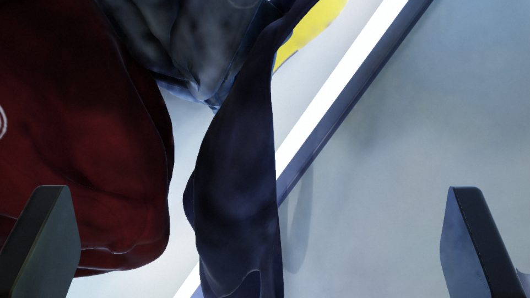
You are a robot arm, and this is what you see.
Tell me whether the dark blue cap at (252, 266) is left or right of the end effector.
left
Find which of point (426, 220) and point (276, 143) is closer to the robot's fingertips.
point (426, 220)
Approach-axis distance from fingertips to the dark blue cap at (252, 266), please. (Unit: millimeters) Digits only.
145
